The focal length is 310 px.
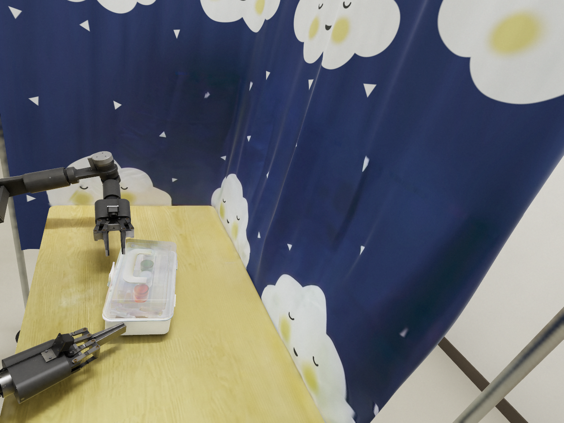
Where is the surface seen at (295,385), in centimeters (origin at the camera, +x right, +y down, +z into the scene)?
(3.4, 43.1, 76.7)

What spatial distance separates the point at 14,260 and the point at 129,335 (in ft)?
4.996

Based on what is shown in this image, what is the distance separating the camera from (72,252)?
94.6 centimetres

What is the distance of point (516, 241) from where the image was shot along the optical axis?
67.21 inches

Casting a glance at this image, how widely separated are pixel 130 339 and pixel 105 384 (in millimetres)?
114

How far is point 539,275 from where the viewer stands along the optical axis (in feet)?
5.298

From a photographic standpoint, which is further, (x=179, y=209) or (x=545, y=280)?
(x=545, y=280)

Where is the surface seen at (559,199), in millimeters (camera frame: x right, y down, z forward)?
(1385, -58, 1546)

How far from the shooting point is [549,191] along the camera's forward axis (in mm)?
1581

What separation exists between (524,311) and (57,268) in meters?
2.136

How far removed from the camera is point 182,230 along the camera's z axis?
46.85 inches

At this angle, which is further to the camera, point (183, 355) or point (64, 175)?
point (64, 175)

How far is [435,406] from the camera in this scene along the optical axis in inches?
66.11

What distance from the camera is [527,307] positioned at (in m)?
1.662

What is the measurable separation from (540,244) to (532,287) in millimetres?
236

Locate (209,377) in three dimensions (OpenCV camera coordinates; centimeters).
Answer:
(-17.1, 38.9, 72.7)

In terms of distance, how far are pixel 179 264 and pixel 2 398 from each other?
938mm

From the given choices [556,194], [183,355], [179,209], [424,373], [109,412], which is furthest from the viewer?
[424,373]

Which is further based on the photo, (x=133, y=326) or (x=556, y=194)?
(x=556, y=194)

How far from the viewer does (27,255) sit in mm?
1821

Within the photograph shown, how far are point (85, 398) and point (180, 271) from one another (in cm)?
42.3

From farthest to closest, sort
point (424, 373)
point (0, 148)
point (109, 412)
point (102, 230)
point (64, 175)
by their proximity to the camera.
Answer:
point (424, 373) → point (0, 148) → point (64, 175) → point (102, 230) → point (109, 412)

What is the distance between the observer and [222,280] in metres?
1.018
